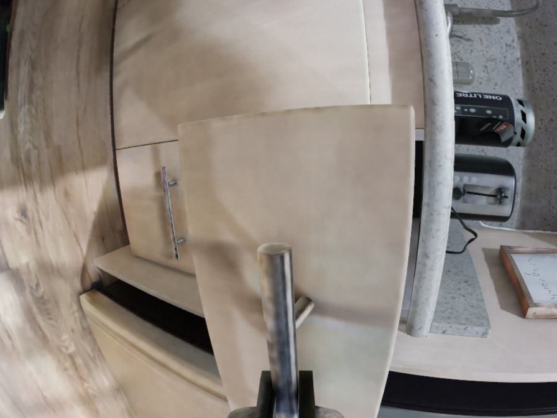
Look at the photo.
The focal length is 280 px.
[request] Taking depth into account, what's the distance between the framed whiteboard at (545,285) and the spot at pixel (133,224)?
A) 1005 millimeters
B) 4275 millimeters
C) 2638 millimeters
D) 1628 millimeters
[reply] A
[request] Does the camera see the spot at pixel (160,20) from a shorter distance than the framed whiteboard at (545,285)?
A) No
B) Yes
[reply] A
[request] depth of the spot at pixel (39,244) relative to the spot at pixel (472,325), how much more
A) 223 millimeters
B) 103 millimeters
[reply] A
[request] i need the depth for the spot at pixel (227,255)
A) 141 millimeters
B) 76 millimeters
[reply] A
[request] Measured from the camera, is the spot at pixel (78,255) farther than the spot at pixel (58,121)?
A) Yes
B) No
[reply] A
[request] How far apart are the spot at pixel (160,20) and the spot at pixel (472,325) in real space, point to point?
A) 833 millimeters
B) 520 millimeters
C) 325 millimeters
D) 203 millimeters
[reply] A
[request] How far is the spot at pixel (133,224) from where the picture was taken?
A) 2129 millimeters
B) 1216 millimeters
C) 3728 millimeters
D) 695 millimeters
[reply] D
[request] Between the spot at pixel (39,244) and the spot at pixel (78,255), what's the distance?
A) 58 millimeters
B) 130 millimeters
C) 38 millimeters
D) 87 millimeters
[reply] B
